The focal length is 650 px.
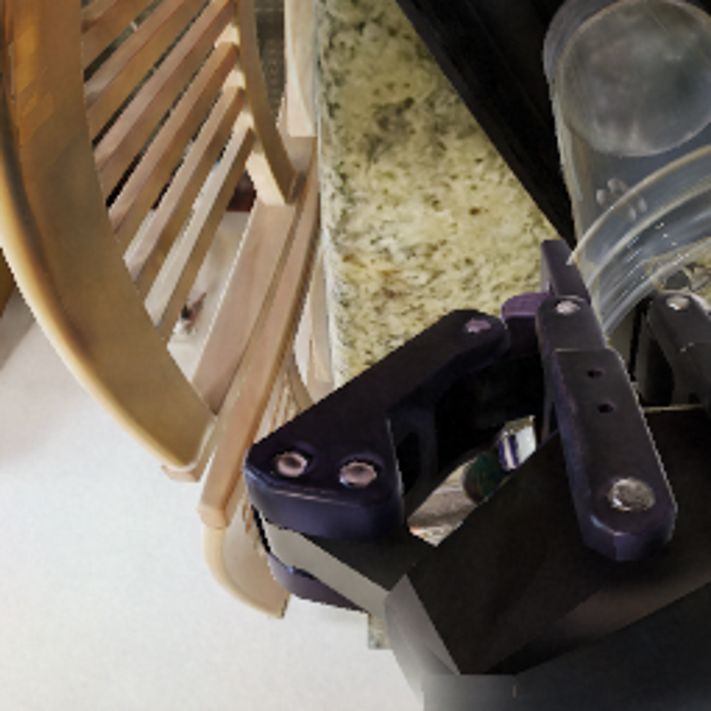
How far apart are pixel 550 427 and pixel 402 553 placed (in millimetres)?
36

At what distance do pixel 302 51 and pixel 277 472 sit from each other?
647mm

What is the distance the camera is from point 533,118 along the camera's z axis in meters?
0.277

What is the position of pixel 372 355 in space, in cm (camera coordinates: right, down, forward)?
(1.2, 0.0, 46.9)

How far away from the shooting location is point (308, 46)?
63.2 cm

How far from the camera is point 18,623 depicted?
37.82 inches

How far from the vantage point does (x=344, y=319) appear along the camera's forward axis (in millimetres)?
436

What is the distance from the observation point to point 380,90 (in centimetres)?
28.9

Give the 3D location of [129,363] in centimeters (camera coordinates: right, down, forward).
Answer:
(-14.9, 0.8, 41.1)

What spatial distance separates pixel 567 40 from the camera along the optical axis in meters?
0.204

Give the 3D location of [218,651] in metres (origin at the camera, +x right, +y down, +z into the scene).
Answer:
(-0.228, 0.473, 0.954)

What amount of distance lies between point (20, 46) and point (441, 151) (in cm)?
20.9

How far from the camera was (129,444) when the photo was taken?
45.86 inches

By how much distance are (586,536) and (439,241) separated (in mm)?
311

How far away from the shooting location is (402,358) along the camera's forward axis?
111mm

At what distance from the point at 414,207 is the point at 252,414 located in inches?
13.34

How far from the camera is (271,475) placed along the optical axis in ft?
0.292

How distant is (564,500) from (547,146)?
0.242 metres
